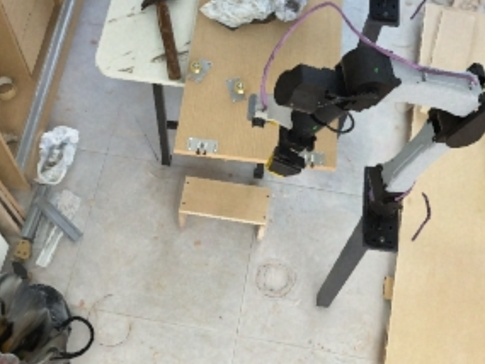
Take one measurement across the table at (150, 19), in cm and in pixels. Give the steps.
Real size ~ 24.2 cm
Opposite edges: (107, 12), (193, 26)
Size in pixels = sqrt((193 - 107)**2 + (26 - 12)**2) = 87 px
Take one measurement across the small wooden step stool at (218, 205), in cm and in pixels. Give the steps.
Real size ~ 30.1 cm
Opposite edges: (180, 199), (267, 214)
Size in pixels = sqrt((267 - 180)**2 + (214 - 199)**2) = 88 px
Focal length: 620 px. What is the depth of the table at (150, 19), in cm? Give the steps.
Depth = focal length * real size / size in pixels = 620 * 24.2 / 87 = 172.5 cm
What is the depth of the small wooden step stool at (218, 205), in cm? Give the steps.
Depth = focal length * real size / size in pixels = 620 * 30.1 / 88 = 212.1 cm
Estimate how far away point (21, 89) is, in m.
2.354
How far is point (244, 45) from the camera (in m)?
1.636
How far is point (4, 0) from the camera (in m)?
2.035
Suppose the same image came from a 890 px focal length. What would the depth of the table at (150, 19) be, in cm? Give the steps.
Depth = focal length * real size / size in pixels = 890 * 24.2 / 87 = 247.6 cm
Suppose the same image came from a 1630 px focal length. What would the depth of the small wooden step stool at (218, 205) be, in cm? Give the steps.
Depth = focal length * real size / size in pixels = 1630 * 30.1 / 88 = 557.5 cm
